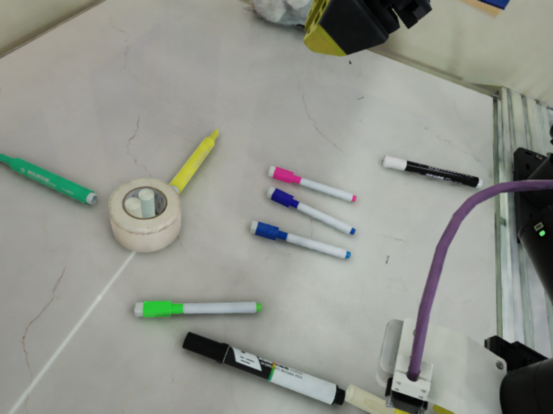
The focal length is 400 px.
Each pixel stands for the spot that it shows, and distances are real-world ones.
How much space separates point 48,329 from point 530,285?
0.518 m

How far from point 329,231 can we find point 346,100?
0.905ft

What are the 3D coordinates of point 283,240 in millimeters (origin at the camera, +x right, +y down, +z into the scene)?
(8, 38, 447)

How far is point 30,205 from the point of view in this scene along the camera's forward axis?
1.350 feet

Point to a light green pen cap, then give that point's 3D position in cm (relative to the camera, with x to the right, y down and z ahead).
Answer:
(149,309), at (-11.4, 9.2, 35.5)

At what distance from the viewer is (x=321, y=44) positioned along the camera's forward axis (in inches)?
13.16

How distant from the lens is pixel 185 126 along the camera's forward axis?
1.747 feet

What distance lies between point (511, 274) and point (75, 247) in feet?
1.624

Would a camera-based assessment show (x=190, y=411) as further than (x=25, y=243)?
No

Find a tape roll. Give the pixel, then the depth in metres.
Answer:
(150, 229), 0.378 metres

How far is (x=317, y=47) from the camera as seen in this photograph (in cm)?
34.3

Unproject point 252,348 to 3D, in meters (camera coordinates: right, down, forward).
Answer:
(-0.022, 0.131, 0.364)

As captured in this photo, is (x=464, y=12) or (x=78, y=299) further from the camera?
(x=464, y=12)

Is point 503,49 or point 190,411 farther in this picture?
point 503,49

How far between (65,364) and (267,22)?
2.196 feet

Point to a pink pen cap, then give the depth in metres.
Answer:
(279,172), 0.498 metres

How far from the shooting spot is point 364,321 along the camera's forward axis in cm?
40.3

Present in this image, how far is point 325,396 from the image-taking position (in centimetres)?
33.6

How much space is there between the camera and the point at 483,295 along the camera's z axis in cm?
45.3

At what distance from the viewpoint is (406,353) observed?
10.29 inches
